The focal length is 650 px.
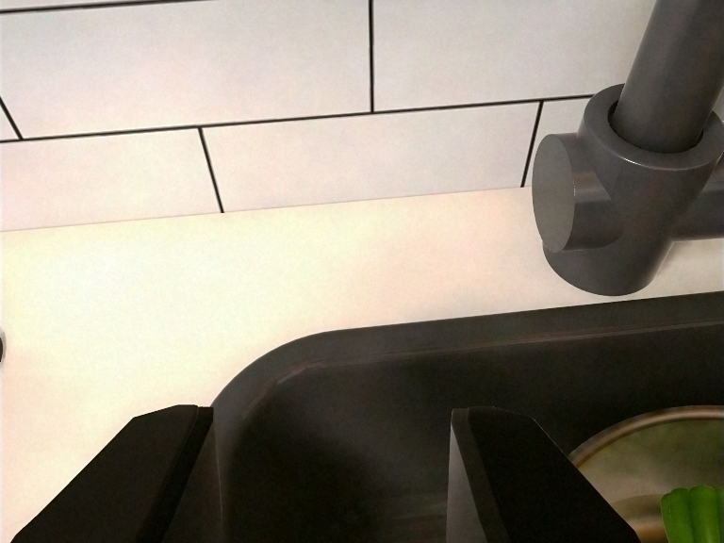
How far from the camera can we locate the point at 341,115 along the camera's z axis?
0.185 meters

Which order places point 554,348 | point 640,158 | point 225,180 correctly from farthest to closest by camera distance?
1. point 225,180
2. point 554,348
3. point 640,158

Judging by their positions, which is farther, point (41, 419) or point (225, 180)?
point (225, 180)

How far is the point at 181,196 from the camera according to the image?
203 millimetres

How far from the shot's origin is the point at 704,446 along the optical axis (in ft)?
0.585

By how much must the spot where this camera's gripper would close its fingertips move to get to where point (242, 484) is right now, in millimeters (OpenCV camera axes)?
(-25, 22, 54)

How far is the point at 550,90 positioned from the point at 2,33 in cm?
14.3

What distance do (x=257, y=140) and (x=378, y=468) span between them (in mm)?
105

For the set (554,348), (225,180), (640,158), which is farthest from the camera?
(225,180)

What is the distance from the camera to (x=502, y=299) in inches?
7.32

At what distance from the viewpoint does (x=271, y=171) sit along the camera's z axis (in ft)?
0.651

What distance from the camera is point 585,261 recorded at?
17.8cm

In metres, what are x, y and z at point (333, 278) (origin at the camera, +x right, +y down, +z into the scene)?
(-0.009, 0.002, 0.192)

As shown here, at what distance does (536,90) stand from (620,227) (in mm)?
48

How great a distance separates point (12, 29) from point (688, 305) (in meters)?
0.187

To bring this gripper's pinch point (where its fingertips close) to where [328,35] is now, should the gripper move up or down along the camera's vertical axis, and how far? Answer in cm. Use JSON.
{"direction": "up", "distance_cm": 8.9}

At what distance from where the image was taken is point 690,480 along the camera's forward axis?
0.190m

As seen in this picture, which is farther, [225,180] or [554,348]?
[225,180]

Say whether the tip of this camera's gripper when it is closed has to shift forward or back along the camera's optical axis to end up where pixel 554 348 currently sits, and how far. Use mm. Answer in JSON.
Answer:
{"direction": "forward", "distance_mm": 69}

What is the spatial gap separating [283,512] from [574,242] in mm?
107

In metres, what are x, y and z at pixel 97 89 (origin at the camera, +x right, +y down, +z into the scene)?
(-0.070, -0.048, 0.171)

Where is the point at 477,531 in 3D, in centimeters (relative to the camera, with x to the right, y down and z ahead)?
(1.3, 3.0, 7.5)

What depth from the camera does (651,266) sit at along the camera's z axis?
177 millimetres

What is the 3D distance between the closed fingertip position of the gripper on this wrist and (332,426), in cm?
8.2

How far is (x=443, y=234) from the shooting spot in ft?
0.663

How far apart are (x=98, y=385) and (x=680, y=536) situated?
15.9cm

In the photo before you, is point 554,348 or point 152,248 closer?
point 554,348
